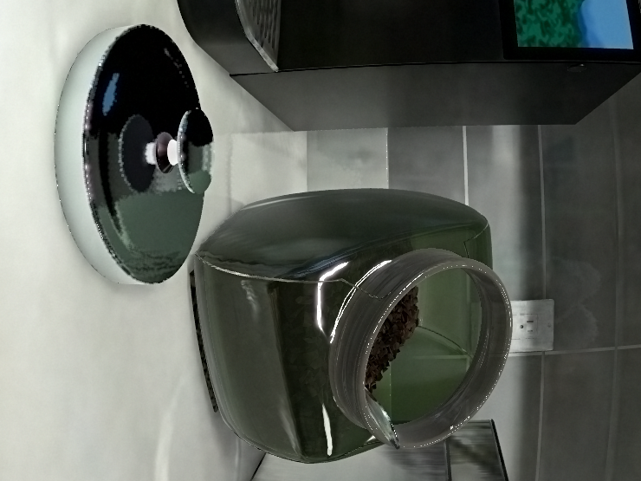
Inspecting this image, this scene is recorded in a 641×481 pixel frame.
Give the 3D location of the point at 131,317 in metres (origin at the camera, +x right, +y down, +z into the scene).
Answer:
(-0.096, 0.039, 0.260)

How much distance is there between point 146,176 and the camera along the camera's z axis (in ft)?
0.783

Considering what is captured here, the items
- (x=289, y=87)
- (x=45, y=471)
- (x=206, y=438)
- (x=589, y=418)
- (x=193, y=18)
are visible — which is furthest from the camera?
(x=589, y=418)

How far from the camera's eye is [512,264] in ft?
2.174

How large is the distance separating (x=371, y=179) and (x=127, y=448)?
1.606ft

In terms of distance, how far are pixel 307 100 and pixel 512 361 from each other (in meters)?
0.432

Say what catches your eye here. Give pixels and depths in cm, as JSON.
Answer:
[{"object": "black round lid", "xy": [119, 173], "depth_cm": 21.7}, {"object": "glass container", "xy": [266, 286], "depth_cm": 28.7}]

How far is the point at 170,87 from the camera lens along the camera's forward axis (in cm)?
25.9

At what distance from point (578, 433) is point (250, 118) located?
0.585m

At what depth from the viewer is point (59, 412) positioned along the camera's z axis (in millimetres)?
196

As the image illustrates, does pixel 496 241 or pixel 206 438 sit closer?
pixel 206 438

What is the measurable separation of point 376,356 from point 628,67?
0.979 ft

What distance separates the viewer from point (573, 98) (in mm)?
448

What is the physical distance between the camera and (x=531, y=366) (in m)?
0.660

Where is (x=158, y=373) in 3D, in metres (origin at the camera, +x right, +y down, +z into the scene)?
(-0.090, 0.075, 0.287)

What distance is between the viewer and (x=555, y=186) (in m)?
0.650

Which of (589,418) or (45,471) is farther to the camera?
(589,418)

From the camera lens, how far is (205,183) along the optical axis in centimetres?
25.8
